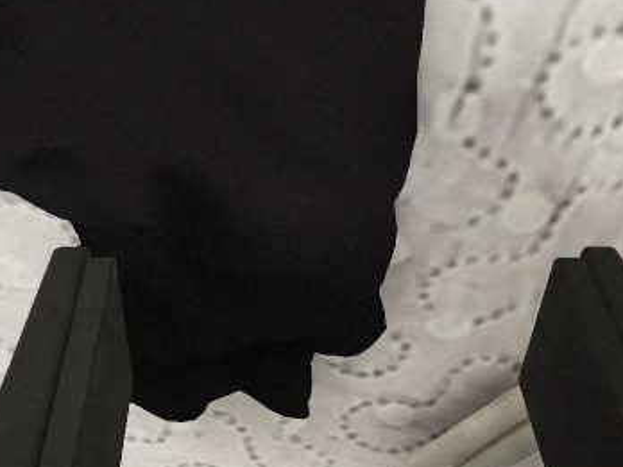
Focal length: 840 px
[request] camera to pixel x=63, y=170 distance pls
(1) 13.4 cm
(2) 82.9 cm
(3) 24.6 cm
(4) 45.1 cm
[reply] 1
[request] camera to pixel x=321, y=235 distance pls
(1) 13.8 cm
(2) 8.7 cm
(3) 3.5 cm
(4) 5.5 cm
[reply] 1
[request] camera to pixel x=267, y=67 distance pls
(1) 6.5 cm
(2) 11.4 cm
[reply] 2
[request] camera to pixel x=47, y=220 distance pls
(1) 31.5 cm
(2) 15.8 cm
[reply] 2
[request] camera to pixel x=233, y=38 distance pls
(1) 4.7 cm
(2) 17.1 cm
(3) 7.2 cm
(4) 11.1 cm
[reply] 4
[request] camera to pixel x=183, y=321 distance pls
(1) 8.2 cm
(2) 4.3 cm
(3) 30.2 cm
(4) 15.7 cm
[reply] 4
